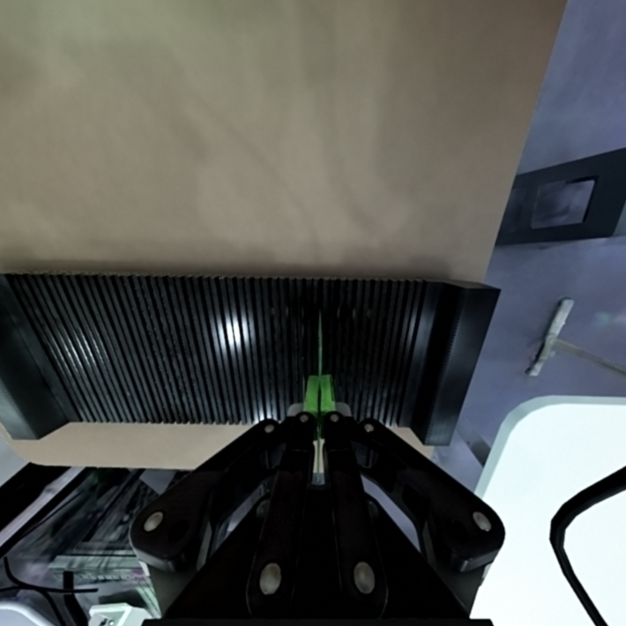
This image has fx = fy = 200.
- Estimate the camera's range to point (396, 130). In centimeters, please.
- 16.7 centimetres.
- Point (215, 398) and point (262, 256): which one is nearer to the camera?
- Point (262, 256).
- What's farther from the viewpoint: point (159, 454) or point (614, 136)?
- Point (614, 136).
